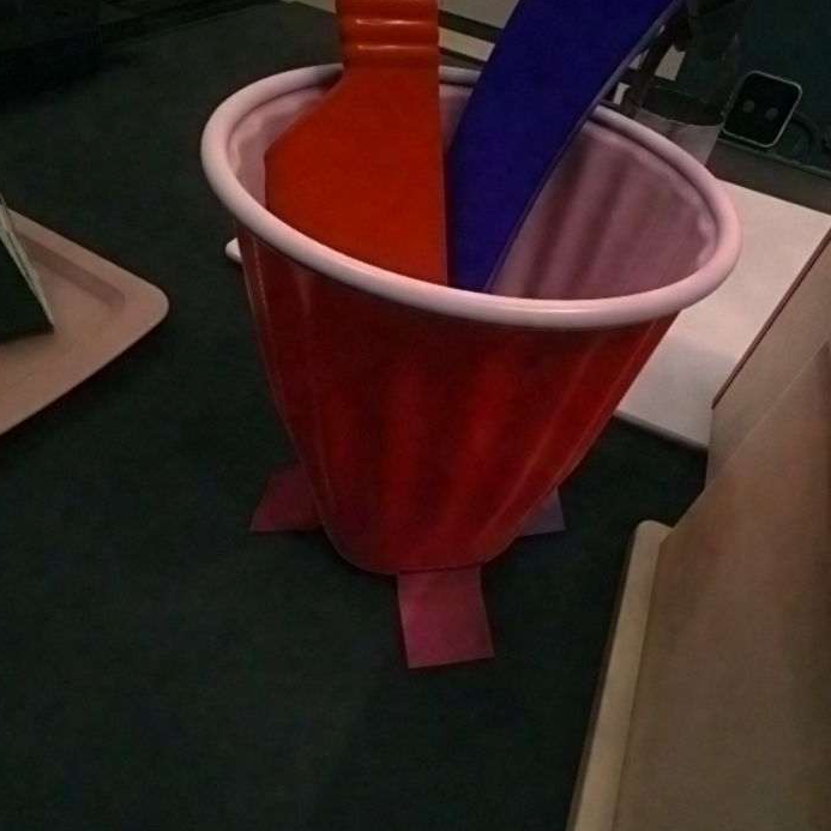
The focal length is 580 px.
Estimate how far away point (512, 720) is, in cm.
14.9
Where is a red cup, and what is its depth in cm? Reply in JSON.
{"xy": [624, 235], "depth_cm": 14.1}
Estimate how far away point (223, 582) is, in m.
0.161
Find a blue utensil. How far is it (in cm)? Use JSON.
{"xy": [567, 60], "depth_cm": 12.5}
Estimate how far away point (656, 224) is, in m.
0.130
